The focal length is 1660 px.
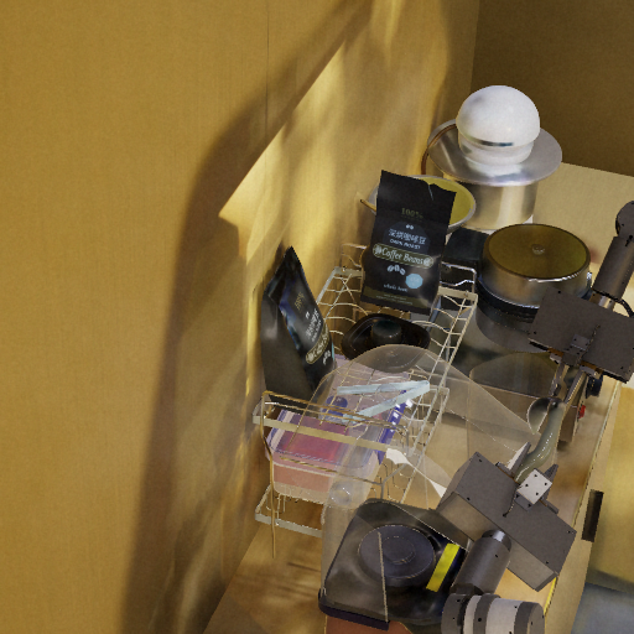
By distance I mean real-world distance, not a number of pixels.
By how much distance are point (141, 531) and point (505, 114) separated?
132.9cm

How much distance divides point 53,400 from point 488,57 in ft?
6.482

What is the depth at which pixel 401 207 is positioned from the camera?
255.1cm

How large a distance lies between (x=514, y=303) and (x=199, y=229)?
82.8 cm

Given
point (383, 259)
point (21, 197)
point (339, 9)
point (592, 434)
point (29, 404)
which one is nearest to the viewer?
point (21, 197)

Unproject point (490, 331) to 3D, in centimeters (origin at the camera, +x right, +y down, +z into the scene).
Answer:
(28.9, 2.4, 275.9)

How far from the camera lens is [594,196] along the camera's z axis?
3.435m

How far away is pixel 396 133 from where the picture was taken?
9.605ft

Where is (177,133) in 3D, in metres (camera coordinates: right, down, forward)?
(-0.156, -0.206, 1.859)

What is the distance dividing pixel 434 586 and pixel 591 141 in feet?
4.850

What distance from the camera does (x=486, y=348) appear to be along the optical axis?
2.870m

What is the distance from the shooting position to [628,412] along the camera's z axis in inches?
125.49

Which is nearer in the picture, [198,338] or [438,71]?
[198,338]

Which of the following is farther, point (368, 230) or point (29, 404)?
point (368, 230)

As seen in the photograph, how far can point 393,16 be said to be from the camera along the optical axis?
2707mm

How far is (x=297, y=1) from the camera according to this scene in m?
2.184

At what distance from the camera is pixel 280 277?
91.57 inches
